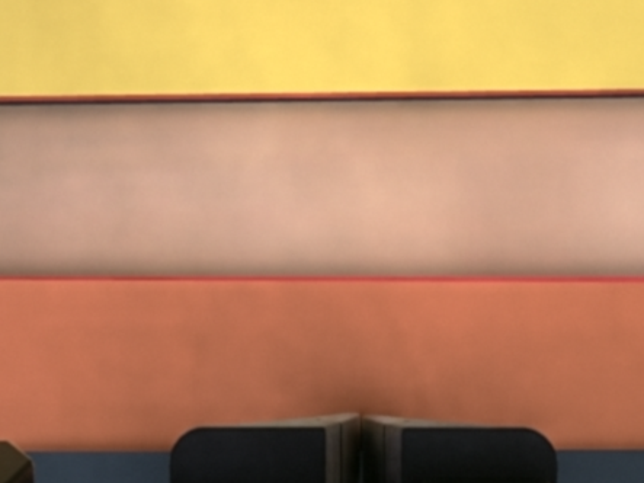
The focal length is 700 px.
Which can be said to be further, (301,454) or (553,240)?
(553,240)

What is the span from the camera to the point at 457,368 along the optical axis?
19.9 centimetres

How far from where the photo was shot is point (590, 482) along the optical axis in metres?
0.198

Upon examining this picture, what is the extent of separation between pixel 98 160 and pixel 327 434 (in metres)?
0.113

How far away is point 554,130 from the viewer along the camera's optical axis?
194mm

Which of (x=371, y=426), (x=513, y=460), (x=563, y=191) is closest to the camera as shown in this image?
(x=513, y=460)

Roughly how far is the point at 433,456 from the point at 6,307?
0.135 meters

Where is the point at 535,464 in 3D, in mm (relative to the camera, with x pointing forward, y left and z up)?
(128, -39, -41)

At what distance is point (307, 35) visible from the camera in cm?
19.0

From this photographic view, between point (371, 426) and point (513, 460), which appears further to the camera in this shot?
point (371, 426)

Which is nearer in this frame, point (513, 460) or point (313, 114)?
point (513, 460)

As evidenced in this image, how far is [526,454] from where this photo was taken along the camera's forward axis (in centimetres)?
12.8

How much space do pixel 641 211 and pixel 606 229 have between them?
0.036 ft

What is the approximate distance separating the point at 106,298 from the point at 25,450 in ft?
0.169

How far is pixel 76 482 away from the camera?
0.208 m

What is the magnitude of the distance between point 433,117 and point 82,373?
125 mm

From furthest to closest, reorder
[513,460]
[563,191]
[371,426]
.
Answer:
[563,191], [371,426], [513,460]

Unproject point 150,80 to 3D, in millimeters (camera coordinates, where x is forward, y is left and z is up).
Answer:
(193, 47, 44)

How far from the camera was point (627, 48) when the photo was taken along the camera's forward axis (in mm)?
184

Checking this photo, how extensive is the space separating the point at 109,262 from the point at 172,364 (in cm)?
3.5

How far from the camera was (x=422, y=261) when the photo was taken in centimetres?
20.0

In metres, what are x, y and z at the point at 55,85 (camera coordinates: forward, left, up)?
(0.195, 0.073, 0.043)

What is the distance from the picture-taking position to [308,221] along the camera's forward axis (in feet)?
0.661
